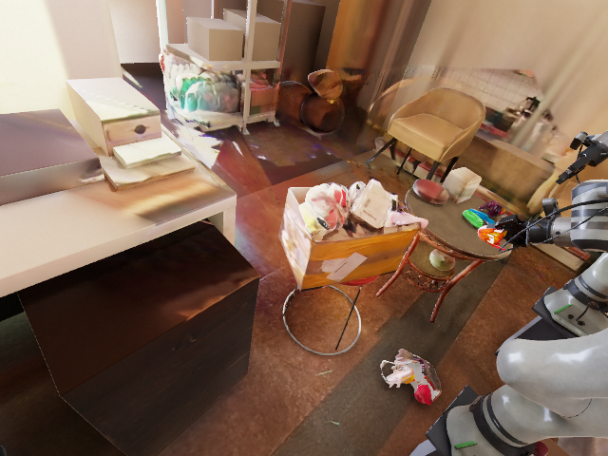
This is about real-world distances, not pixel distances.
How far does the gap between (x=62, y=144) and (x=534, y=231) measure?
1.297m

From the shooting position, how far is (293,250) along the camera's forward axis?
100.2 cm

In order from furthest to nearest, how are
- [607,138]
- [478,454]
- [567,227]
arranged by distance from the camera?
1. [607,138]
2. [567,227]
3. [478,454]

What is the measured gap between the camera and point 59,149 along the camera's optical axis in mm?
688

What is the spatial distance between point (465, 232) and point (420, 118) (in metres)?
1.281

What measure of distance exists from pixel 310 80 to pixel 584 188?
210.6 cm

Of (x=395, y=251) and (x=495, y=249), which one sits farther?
(x=495, y=249)

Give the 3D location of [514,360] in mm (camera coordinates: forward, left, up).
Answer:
(580, -403, -254)

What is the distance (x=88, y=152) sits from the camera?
70.1 cm

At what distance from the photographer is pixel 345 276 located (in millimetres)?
1000

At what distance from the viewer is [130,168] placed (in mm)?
764

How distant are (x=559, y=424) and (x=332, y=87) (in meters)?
2.509

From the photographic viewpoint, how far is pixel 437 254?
56.65 inches

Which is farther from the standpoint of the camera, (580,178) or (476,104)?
(476,104)

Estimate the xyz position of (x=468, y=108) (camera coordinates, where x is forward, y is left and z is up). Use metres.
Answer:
(2.178, -1.185, 0.857)

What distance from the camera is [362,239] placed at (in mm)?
886

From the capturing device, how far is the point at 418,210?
4.171 feet
